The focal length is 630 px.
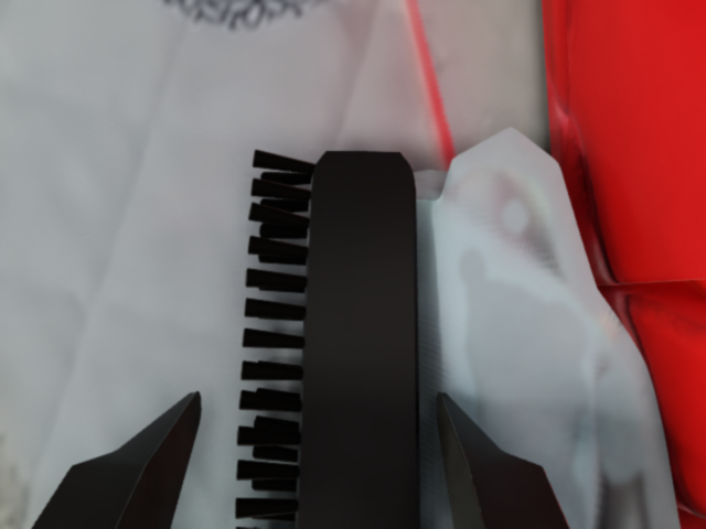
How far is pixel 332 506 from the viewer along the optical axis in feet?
0.41

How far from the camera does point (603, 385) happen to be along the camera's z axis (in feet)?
0.40

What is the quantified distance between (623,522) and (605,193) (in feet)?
0.21

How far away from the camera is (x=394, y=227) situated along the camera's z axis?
13.8 cm

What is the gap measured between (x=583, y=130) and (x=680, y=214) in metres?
0.03

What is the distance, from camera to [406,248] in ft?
0.45

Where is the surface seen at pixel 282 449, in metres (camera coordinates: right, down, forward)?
(-0.016, 0.043, 0.147)

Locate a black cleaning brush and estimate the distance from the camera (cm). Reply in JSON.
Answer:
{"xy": [340, 313], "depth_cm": 13.3}

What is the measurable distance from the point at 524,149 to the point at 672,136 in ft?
0.09

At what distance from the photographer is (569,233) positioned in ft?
0.42

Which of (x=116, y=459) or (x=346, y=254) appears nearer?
(x=116, y=459)

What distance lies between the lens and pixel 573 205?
0.14m

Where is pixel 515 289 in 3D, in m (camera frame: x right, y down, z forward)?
(0.034, 0.005, 0.130)

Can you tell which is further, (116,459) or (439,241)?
(439,241)

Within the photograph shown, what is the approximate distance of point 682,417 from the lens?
114mm

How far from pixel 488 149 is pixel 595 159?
0.077 ft

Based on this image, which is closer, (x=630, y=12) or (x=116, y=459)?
(x=116, y=459)

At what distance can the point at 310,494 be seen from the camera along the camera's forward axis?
0.13m
